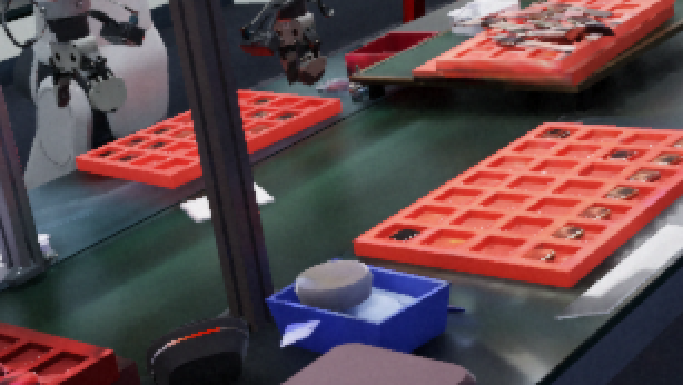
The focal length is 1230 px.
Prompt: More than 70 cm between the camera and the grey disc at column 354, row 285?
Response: yes

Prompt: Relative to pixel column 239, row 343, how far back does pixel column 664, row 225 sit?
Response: about 26 cm

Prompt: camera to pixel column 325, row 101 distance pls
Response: about 218 cm

